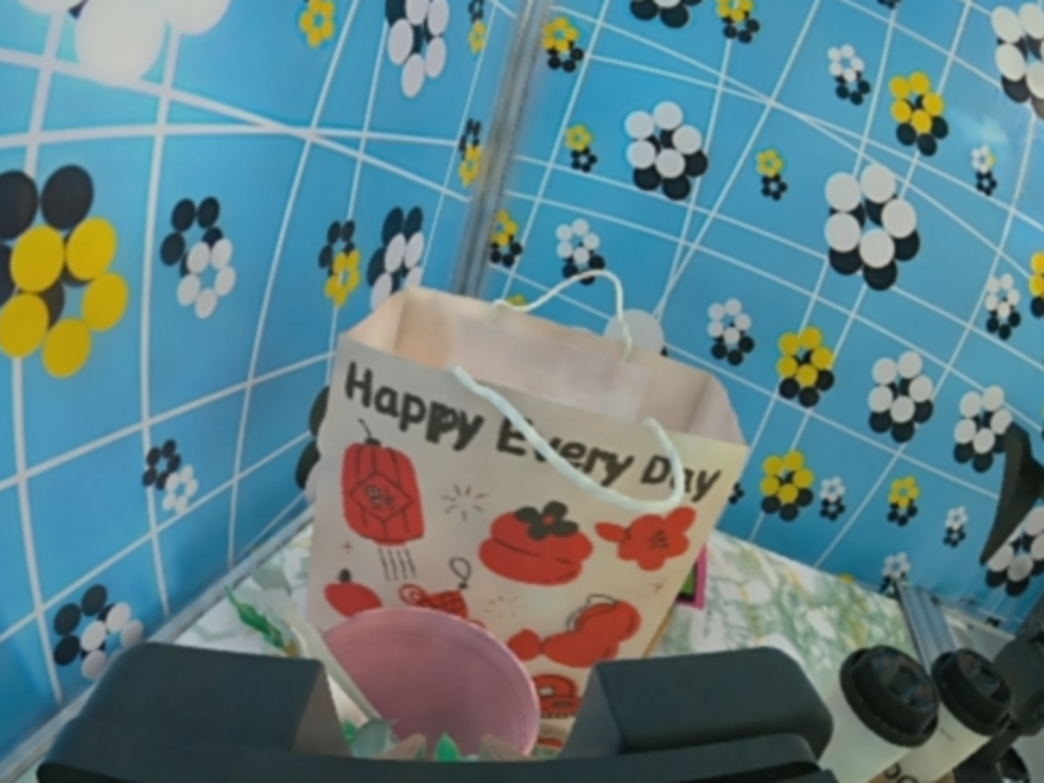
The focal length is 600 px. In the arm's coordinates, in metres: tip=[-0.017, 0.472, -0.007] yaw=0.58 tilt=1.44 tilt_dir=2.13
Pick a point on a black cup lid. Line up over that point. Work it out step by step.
Black cup lid: at (880, 692)
Where the gripper would land: (438, 778)
Offset right in the image ≈ 0.297 m
Offset up in the image ≈ 0.094 m
Image right, in the arm's axes = (cos(yaw), sin(yaw)) = (cos(0.58), sin(0.58)) = (0.836, 0.548)
Image up, in the arm's axes = (-sin(yaw), cos(yaw)) = (-0.548, 0.836)
Move = offset right × image right + offset up × image up = 0.297 × (0.836, 0.548) + 0.094 × (-0.548, 0.836) = (0.197, 0.241) m
New position = tip + move = (-0.017, 0.472) + (0.197, 0.241) = (0.180, 0.713) m
Distance to move = √(0.197² + 0.241²) = 0.311 m
Lined up before the move (within 0.02 m)? 0.311 ≥ 0.02, so no
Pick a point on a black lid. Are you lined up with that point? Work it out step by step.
Black lid: at (980, 692)
Where the gripper would land: (438, 778)
Offset right in the image ≈ 0.413 m
Offset up in the image ≈ 0.083 m
Image right, in the arm's axes = (cos(yaw), sin(yaw)) = (cos(0.58), sin(0.58)) = (0.836, 0.548)
Image up, in the arm's axes = (-sin(yaw), cos(yaw)) = (-0.548, 0.836)
Move = offset right × image right + offset up × image up = 0.413 × (0.836, 0.548) + 0.083 × (-0.548, 0.836) = (0.300, 0.296) m
New position = tip + move = (-0.017, 0.472) + (0.300, 0.296) = (0.283, 0.768) m
Distance to move = √(0.300² + 0.296²) = 0.421 m
Lined up (within 0.02 m)? 0.421 ≥ 0.02, so no
